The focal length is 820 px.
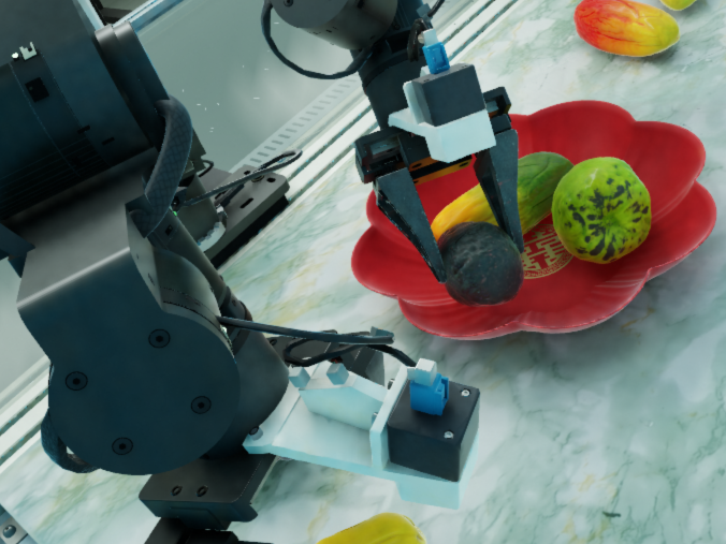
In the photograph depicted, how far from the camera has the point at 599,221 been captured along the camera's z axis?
0.539 meters

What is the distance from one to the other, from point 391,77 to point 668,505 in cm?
29.8

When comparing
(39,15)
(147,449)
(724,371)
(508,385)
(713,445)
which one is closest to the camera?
(147,449)

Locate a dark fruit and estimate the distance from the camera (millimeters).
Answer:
[489,280], 498 millimeters

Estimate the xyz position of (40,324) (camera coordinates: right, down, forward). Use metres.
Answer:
(-0.091, 0.015, 0.232)

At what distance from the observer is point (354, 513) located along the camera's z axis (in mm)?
496

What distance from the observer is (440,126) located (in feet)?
1.421

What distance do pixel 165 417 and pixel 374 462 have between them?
0.100 meters

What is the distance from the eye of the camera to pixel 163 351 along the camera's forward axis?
0.246 m

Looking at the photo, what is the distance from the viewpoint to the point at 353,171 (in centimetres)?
77.9

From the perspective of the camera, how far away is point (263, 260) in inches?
28.30

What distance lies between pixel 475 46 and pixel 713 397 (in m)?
0.522

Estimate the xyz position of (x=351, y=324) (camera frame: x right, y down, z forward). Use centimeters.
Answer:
(-0.9, 4.0, 62.1)

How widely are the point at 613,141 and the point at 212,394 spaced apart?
46.6cm

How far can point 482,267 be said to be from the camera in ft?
1.625

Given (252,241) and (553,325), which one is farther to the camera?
(252,241)

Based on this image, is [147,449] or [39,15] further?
[39,15]

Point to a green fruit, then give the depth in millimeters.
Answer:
(595,229), 541 millimeters

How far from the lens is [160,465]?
0.853 feet
